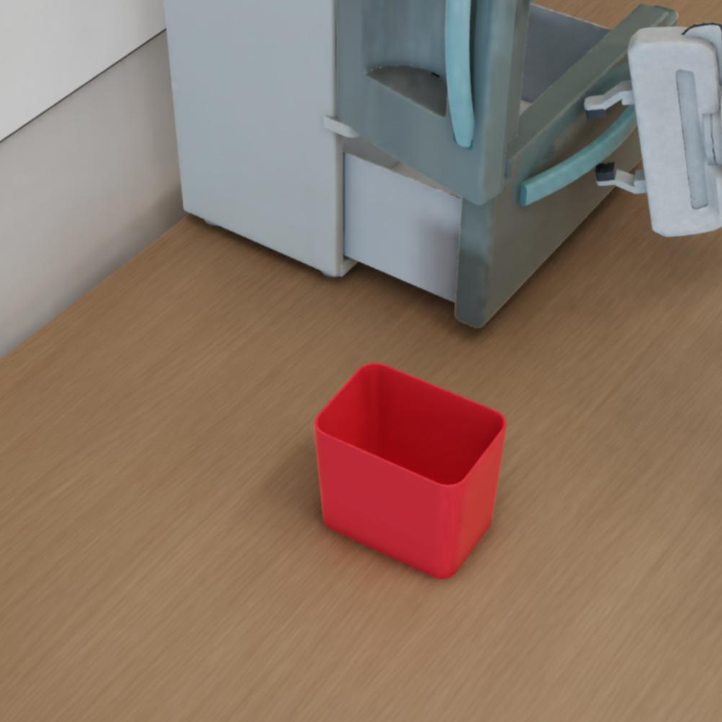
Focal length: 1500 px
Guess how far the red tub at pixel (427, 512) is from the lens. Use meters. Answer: 1.17
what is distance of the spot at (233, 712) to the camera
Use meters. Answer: 1.13
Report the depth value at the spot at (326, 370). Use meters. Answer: 1.41
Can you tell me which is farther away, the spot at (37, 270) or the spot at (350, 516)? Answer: spot at (37, 270)
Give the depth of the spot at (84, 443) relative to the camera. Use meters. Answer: 1.34
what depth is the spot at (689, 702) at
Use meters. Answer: 1.14
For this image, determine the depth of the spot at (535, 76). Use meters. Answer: 1.66
